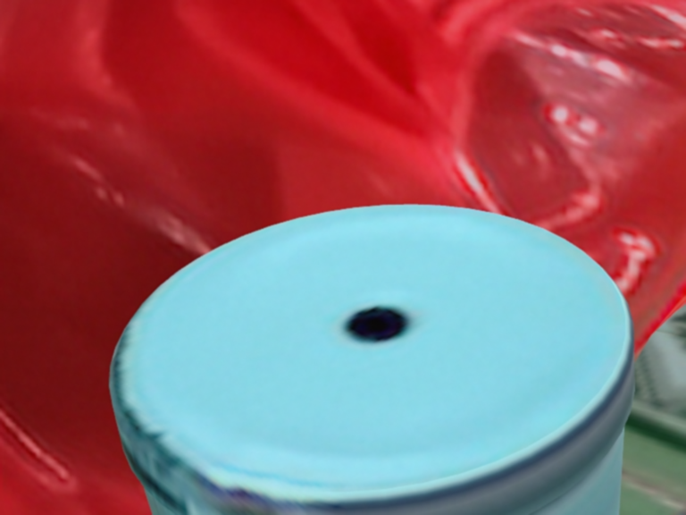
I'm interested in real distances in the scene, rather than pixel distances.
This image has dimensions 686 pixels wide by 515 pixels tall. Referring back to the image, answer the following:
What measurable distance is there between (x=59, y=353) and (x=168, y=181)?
7.4cm

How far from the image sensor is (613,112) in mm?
474

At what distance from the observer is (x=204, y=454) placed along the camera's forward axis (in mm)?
274

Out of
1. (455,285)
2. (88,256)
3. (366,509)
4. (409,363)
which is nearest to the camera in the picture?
(366,509)

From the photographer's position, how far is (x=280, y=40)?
1.392ft

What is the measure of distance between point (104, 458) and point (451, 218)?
188 millimetres

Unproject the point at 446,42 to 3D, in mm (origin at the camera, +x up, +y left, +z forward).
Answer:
(66, -32, 444)

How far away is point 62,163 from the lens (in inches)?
17.58

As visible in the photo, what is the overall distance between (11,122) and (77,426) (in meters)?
0.103

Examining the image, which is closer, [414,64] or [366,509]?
[366,509]

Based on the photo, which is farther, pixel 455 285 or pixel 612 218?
pixel 612 218

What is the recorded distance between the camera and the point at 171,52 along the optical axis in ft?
1.398

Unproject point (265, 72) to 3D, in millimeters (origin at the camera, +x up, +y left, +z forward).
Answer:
(55, 23, 426)

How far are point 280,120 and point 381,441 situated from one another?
0.585ft

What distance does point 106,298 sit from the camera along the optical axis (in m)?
0.461

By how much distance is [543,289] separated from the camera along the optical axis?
0.311 m

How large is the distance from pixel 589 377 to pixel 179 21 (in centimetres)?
19.6

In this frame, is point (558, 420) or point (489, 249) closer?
point (558, 420)

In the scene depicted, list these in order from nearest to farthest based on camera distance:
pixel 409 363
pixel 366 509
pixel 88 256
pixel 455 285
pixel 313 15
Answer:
pixel 366 509
pixel 409 363
pixel 455 285
pixel 313 15
pixel 88 256

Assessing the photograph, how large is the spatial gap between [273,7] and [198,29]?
0.076 ft

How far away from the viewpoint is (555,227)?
1.522 feet

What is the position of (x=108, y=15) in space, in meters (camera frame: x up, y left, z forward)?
(0.072, 0.070, 0.431)

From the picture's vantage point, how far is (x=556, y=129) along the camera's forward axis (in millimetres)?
461
